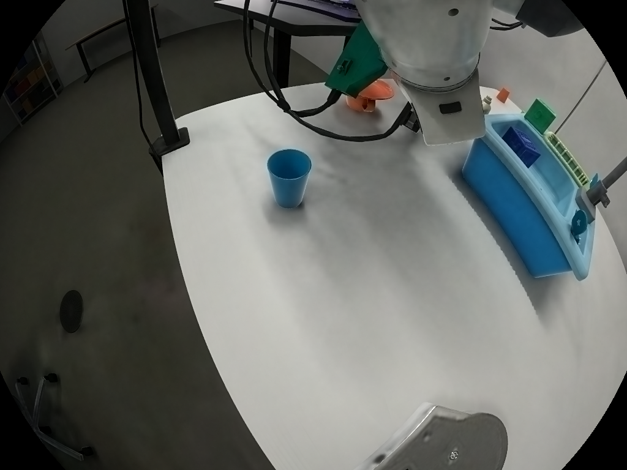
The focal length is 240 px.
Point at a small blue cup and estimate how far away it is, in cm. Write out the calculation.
Pixel: (283, 169)
Edge pixels: (278, 205), (293, 149)
Size in pixels = √((293 - 278)² + (205 - 149)²) = 58 px
Physical size ≈ 6.1 cm
Depth = focal length · physical size / size in pixels = 240 · 6.1 / 58 = 25.2 cm
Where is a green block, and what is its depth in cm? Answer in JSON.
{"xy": [539, 112], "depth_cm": 26.1}
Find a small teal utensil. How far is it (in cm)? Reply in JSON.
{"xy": [576, 228], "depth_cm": 15.5}
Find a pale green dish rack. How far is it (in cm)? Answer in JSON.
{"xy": [545, 137], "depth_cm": 27.2}
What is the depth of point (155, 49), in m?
0.159
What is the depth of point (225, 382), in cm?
16.4
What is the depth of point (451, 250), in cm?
24.7
